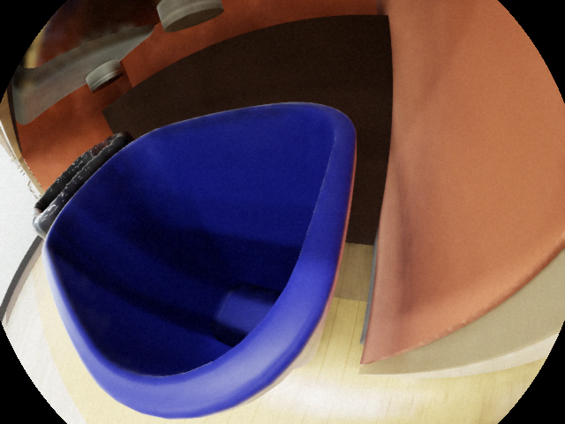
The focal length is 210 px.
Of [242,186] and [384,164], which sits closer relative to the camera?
[242,186]

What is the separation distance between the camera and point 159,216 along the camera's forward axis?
379 mm

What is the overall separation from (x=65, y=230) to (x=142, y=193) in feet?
0.556

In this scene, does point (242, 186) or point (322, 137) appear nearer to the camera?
point (322, 137)

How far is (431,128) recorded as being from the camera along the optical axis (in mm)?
124

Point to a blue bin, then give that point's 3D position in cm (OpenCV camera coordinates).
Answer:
(178, 268), at (-24.1, 13.1, 43.2)

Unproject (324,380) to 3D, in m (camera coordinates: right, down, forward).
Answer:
(0.100, 0.402, 0.377)

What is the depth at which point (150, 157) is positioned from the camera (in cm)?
32.0

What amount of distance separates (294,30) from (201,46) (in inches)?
15.71

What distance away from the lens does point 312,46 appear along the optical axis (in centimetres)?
27.8

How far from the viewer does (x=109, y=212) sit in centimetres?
27.7

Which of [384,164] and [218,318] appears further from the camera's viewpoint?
[218,318]

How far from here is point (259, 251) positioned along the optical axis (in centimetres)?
43.7

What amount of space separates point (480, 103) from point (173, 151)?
1.246ft

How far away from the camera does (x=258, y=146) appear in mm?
253

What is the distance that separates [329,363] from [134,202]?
0.558 metres

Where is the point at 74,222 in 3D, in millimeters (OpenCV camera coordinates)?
(-327, 16, 211)

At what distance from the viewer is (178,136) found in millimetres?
284
